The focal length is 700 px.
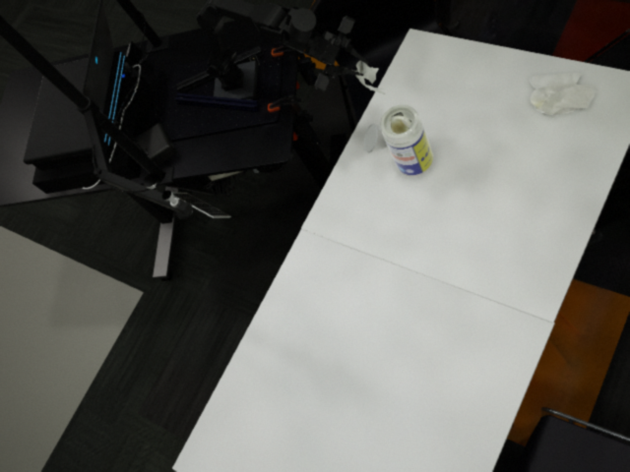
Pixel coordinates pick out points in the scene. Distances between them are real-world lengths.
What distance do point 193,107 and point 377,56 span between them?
2.438 feet

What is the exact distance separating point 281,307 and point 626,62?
4.456ft

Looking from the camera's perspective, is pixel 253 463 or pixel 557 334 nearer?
pixel 253 463

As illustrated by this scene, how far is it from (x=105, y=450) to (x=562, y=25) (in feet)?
8.422

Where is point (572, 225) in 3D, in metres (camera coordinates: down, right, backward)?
(-0.027, 0.663, -1.801)

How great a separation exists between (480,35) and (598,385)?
1570 mm

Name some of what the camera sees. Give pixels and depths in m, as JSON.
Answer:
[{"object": "white tissue", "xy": [372, 73], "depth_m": 1.790}, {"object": "wipes bottle", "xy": [407, 153], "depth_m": 1.899}, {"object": "crumpled wipe", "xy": [558, 99], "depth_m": 1.943}]

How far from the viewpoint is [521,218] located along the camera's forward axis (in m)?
1.854

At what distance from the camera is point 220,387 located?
1935mm

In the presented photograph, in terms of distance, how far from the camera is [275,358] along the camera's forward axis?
1.918 meters

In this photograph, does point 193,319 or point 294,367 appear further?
point 193,319

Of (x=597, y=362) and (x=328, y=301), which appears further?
(x=597, y=362)

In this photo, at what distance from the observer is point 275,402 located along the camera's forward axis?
73.37 inches

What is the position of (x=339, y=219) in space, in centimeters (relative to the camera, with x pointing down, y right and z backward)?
(-4.7, 7.0, -203.6)

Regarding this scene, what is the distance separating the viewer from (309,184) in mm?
3016

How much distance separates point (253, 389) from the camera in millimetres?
1900

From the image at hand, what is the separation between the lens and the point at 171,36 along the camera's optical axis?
8.122 ft

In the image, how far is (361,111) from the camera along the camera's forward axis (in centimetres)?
249.2
